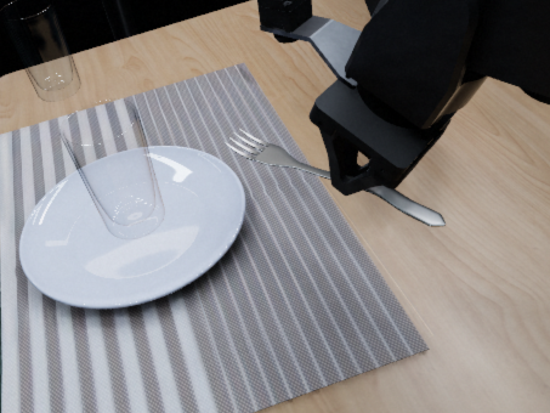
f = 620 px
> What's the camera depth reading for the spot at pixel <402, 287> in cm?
47.7 cm
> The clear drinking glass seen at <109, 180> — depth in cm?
48.6 cm
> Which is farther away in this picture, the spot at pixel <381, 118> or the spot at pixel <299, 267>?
The spot at pixel <299, 267>
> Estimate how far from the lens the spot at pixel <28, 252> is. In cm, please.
53.1 cm
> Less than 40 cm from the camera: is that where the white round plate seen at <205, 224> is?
No
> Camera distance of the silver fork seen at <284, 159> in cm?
49.2 cm
